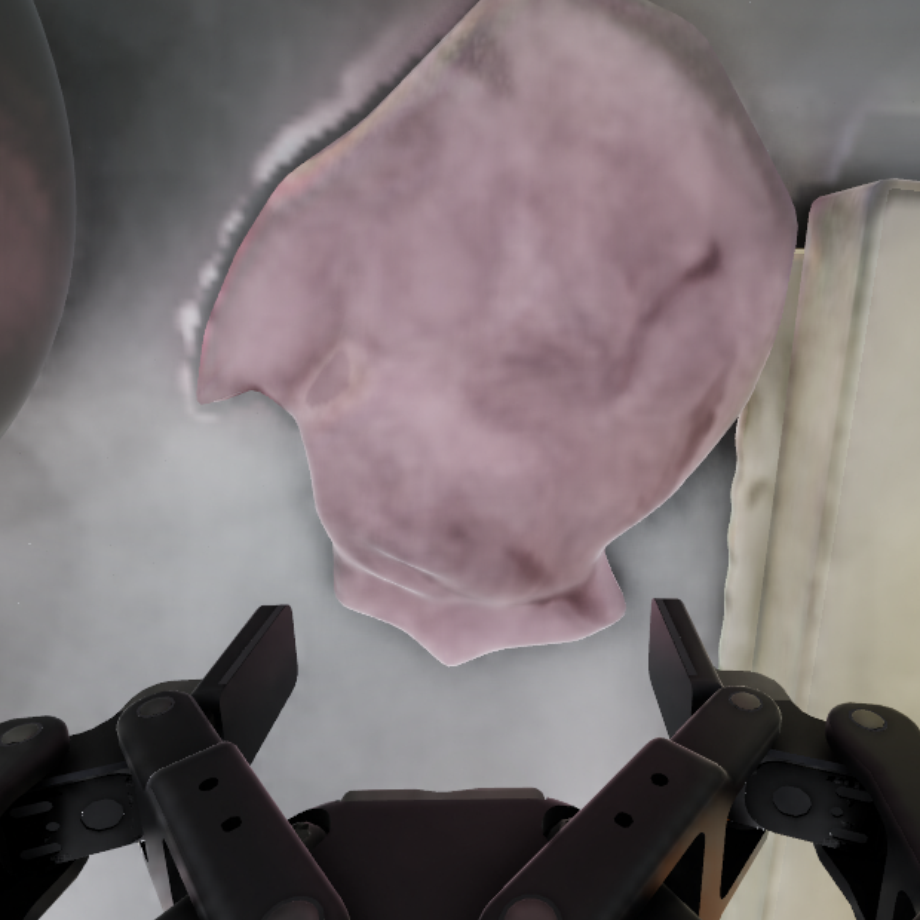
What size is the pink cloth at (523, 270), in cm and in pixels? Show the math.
True size ≈ 16.1 cm
Edge pixels: (335, 597), (673, 13)
Size in the image = √((673 − 335)² + (597 − 13)²) = 675 px
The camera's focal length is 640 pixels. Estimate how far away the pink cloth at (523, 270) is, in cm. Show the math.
Depth = focal length × true size / size in the image = 640 × 16.1 / 675 = 15.3 cm
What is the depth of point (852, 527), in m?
0.14
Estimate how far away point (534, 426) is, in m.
0.15
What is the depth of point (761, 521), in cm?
18.0
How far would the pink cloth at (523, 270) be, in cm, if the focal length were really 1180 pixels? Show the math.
Depth = focal length × true size / size in the image = 1180 × 16.1 / 675 = 28.1 cm
